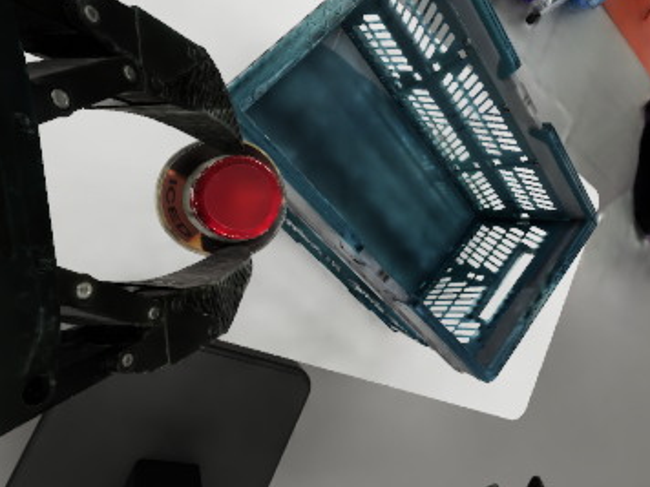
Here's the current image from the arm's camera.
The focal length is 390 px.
1. How far is the dark teal crate at (289,103) to the spot at (240,453)?
about 945 mm
2. How far is the spot at (159,245) from where the picture was taken?
about 551 mm
3. i need the depth for the spot at (194,292)
about 149 mm
